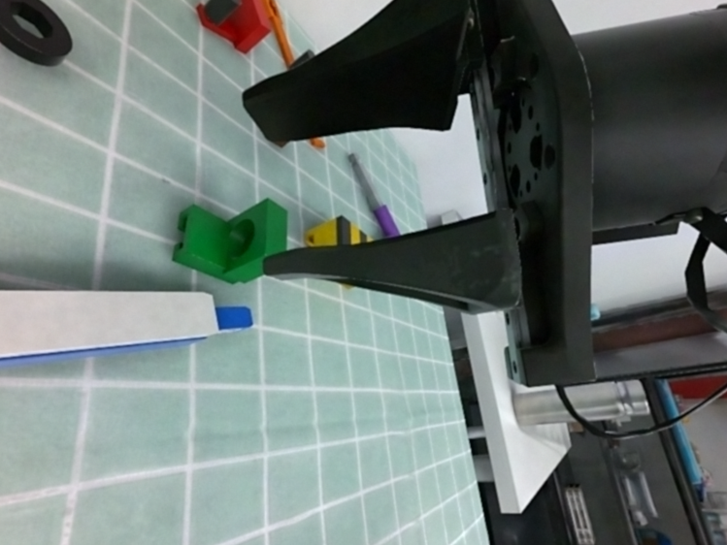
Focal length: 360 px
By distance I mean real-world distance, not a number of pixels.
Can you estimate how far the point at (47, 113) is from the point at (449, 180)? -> 63.9 cm
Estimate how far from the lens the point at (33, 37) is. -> 15.6 cm
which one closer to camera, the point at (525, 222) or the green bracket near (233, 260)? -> the point at (525, 222)
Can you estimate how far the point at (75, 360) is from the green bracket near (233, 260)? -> 8.7 cm
